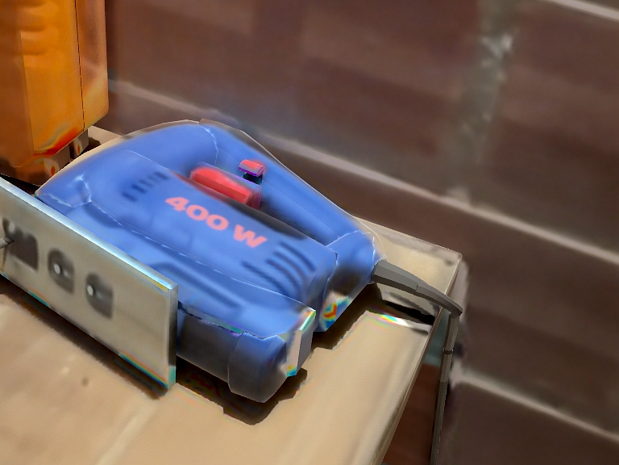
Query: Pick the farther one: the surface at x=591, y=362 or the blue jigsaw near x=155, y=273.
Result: surface at x=591, y=362
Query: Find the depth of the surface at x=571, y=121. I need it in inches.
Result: 21.6
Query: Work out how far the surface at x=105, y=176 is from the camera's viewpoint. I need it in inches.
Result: 22.2
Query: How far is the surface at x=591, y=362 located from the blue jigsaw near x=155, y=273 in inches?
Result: 13.0
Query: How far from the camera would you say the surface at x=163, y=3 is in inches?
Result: 24.4
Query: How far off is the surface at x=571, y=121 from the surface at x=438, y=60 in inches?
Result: 3.4
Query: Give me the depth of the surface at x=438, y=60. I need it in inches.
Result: 22.1
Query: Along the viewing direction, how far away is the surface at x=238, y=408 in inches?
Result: 20.1
